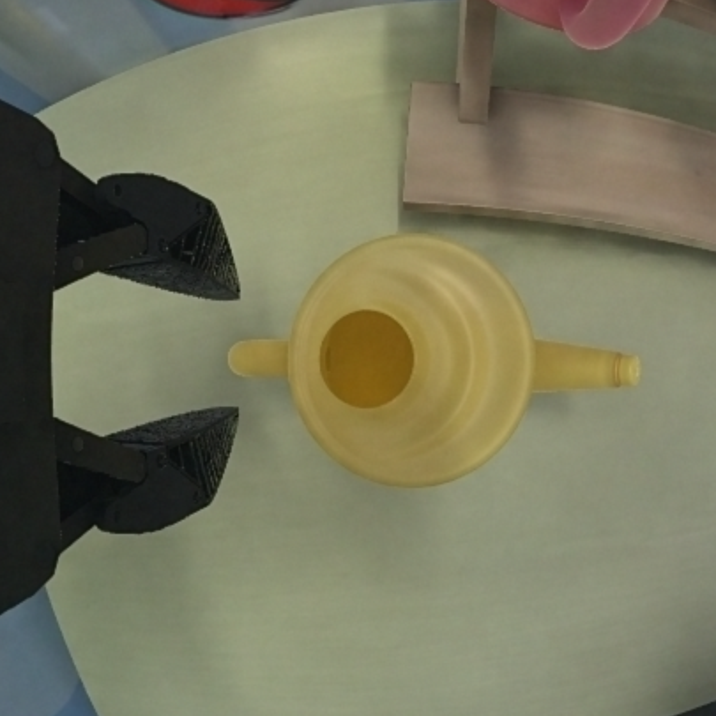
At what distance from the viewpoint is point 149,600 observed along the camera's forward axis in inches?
12.49

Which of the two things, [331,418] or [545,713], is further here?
[545,713]

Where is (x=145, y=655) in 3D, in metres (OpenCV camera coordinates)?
(-0.184, 0.233, 0.319)

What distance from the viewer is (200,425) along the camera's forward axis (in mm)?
158

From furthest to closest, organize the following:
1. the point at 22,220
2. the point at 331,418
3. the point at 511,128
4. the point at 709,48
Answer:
the point at 709,48 → the point at 511,128 → the point at 331,418 → the point at 22,220

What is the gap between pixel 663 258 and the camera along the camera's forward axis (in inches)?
10.83

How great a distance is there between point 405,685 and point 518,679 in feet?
0.279

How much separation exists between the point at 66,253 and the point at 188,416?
0.309 ft

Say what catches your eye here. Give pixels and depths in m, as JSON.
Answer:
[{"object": "yellow watering can", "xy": [366, 361], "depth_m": 0.295}]

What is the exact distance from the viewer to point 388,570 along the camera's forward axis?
0.296 metres

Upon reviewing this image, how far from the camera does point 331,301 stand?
182 millimetres

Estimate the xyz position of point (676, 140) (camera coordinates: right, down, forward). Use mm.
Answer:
(186, -141, 230)

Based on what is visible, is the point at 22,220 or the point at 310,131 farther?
the point at 310,131

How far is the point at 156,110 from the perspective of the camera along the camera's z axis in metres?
0.318

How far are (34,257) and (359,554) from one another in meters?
0.277

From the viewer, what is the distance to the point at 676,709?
10.45 inches

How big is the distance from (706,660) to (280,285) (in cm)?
44.1

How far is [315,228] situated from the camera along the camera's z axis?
0.302 metres
